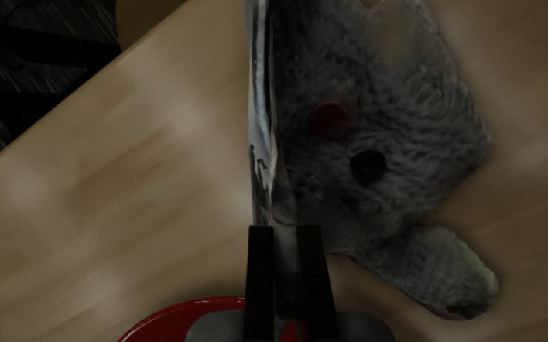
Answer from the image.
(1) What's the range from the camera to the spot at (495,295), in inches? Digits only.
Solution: 8.2
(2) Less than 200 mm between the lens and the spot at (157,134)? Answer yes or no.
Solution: no
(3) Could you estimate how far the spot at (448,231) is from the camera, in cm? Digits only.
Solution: 21.1
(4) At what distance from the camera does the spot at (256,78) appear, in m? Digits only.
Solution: 0.126
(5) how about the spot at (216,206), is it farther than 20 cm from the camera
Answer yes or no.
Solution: yes
